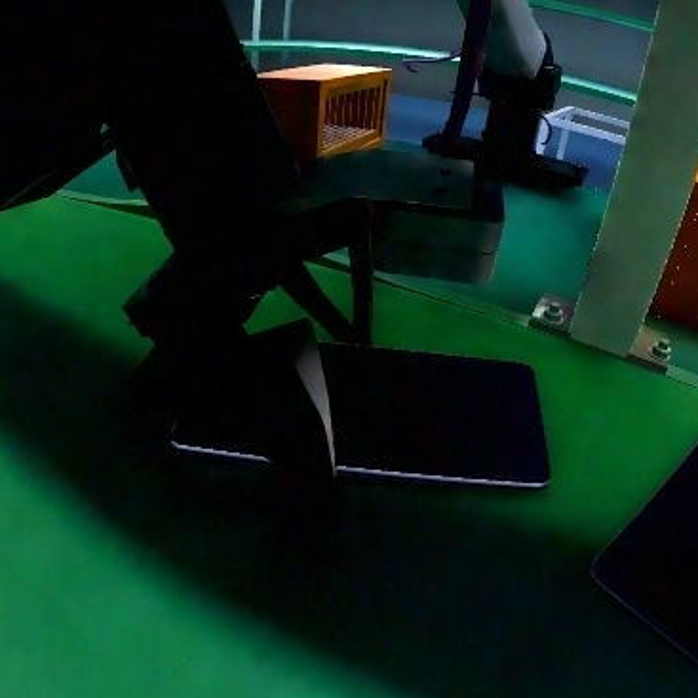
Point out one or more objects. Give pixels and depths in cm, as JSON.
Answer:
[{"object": "rectangular panel", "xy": [470, 440], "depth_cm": 22.3}]

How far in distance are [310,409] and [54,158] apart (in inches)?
4.51

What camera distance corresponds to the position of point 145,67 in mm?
141

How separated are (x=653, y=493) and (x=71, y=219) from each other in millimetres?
538

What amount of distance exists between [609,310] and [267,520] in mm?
223

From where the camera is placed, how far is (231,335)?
160mm

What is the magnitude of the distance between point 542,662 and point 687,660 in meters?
0.059

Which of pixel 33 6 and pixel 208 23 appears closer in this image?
pixel 33 6

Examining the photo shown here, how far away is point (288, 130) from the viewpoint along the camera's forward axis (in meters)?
0.513

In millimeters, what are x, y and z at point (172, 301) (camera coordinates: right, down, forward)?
(-58, -16, 163)

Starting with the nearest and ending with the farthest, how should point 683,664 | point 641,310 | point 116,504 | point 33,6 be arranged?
point 33,6 → point 683,664 → point 116,504 → point 641,310

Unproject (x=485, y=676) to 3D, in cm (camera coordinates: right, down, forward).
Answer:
(4.1, 10.9, 14.3)

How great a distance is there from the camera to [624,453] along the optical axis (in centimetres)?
22.5

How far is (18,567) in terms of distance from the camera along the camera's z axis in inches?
6.77

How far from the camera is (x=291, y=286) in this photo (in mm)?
266

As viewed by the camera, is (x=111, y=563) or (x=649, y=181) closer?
(x=111, y=563)

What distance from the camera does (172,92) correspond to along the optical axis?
0.140 meters

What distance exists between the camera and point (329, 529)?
7.67 inches
